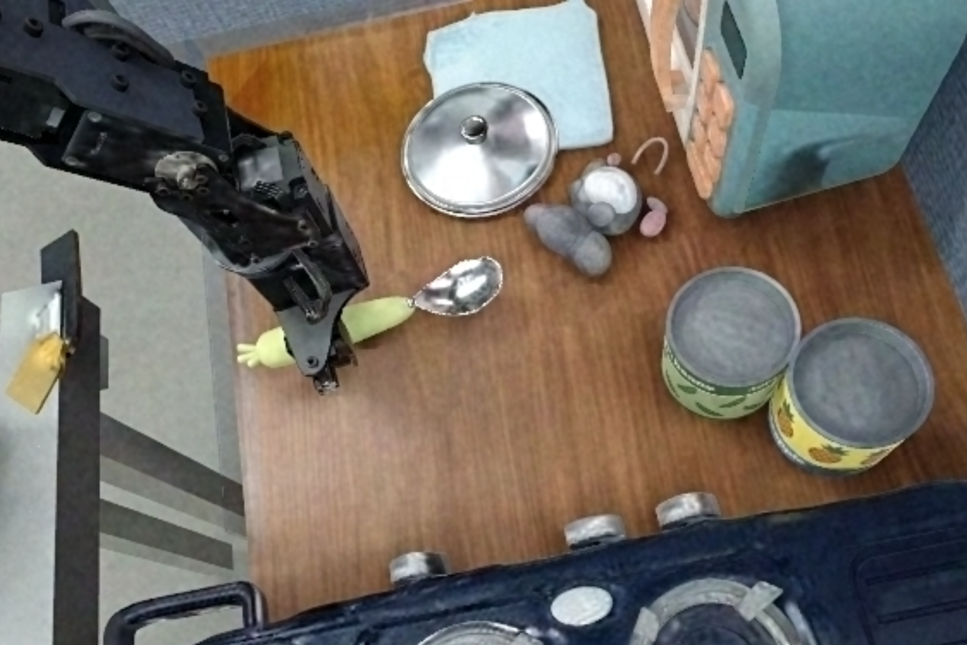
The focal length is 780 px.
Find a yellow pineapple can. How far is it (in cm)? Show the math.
Location: (842, 463)
Edges: (770, 400), (868, 467)
Span in the image = √((868 − 770)² + (467 − 400)²) = 119 px
Actual span ≈ 5.6 cm
Distance = focal length × actual span / span in the image = 780 × 5.6 / 119 = 36.7 cm
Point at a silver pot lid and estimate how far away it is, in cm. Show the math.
Location: (479, 122)
Edges: (400, 148), (558, 148)
Span in the image = 558 − 400 = 158 px
Actual span ≈ 9.9 cm
Distance = focal length × actual span / span in the image = 780 × 9.9 / 158 = 48.9 cm
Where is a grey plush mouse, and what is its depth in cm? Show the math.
Location: (594, 200)
Edges: (552, 249), (639, 186)
Span in the image = √((639 − 552)² + (249 − 186)²) = 107 px
Actual span ≈ 6.3 cm
Distance = focal length × actual span / span in the image = 780 × 6.3 / 107 = 45.9 cm
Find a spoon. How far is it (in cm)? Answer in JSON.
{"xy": [449, 293], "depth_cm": 43.5}
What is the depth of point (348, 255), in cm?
34.5
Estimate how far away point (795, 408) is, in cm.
35.8
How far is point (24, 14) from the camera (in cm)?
23.1
